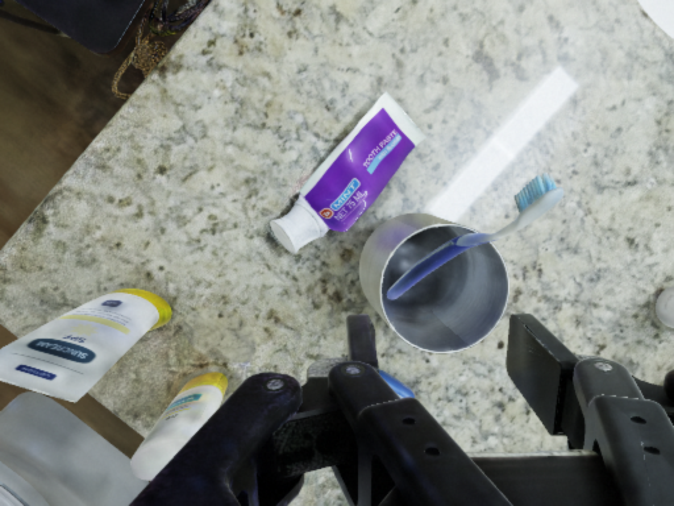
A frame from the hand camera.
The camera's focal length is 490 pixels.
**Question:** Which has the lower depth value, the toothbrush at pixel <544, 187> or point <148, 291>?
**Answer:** The toothbrush at pixel <544, 187>.

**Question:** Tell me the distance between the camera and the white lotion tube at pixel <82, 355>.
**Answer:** 275 mm.

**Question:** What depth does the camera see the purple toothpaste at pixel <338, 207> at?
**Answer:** 382 mm.

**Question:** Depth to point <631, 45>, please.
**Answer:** 392 mm.

